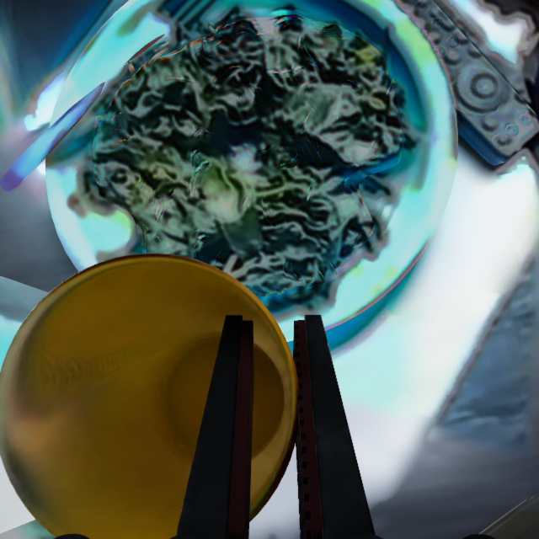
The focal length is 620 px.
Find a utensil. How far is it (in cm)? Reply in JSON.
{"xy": [43, 147], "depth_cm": 36.8}
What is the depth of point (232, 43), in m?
0.366
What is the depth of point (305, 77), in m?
0.352
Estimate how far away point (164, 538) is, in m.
0.158
